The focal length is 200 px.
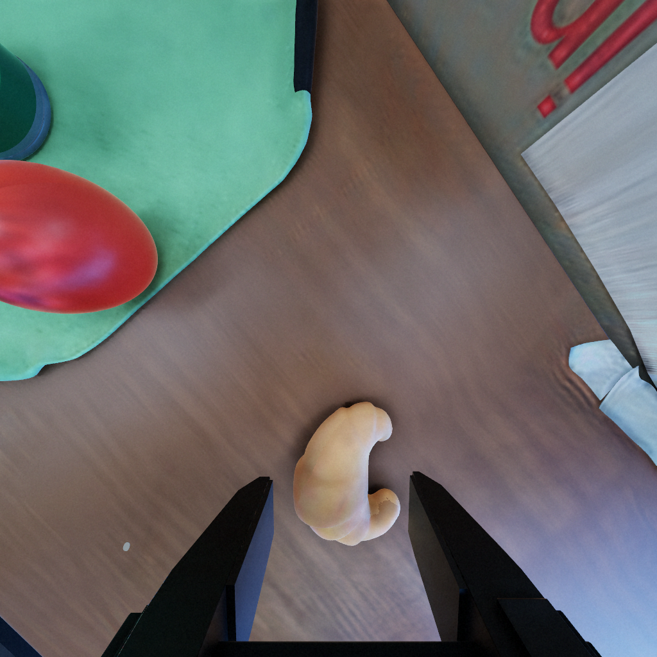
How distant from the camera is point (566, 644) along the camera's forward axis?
0.115ft

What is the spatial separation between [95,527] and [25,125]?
0.185 m

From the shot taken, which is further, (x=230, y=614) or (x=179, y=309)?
(x=179, y=309)

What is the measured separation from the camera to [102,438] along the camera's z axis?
99 mm

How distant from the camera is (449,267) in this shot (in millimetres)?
97

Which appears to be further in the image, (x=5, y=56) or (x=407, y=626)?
(x=407, y=626)

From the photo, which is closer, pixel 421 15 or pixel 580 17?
pixel 580 17

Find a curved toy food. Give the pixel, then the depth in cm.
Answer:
(348, 511), 7.7 cm

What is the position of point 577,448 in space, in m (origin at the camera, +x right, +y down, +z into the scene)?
(0.132, 0.063, 0.106)

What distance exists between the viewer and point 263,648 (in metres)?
0.040

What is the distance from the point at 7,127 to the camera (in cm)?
7.7

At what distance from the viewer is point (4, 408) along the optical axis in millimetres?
96

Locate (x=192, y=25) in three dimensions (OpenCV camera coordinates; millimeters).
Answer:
(-58, -130, 85)

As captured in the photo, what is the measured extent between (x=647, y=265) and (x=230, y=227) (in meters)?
0.175

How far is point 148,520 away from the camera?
0.102 meters

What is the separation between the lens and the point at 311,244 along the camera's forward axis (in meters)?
0.095

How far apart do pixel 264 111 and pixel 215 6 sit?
0.151 ft

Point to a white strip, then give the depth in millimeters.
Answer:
[634, 417], 102 millimeters

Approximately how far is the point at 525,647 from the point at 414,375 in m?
0.074
